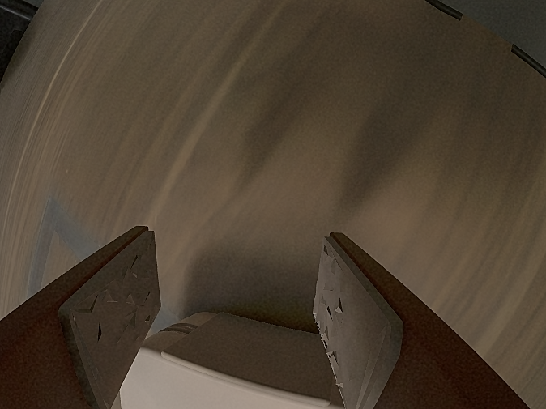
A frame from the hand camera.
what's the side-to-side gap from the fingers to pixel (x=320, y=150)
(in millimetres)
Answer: Right: 33 millimetres
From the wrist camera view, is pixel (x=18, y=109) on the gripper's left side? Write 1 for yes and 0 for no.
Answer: 1
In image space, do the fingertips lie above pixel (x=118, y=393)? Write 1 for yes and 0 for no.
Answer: 1
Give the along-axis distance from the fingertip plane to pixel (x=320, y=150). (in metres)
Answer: Approximately 0.055 metres
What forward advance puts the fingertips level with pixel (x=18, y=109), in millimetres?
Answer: Approximately 163 millimetres
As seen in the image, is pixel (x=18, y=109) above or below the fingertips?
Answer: Above
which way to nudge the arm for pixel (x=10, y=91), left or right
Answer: Left
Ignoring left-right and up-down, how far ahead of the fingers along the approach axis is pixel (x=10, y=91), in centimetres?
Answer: Approximately 18.4 centimetres
